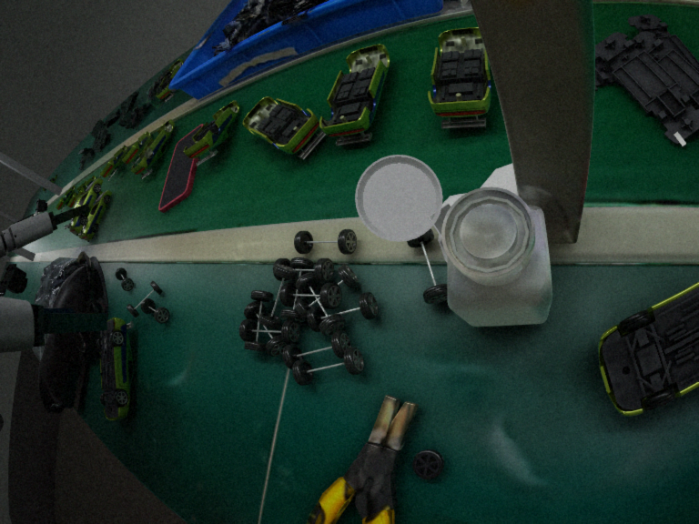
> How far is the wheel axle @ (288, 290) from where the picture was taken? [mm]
about 294mm
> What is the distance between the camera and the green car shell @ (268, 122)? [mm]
about 402mm
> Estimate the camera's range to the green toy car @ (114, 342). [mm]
about 378mm
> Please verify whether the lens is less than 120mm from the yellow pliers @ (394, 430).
no
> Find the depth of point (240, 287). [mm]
about 350mm
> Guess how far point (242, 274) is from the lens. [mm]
about 356mm
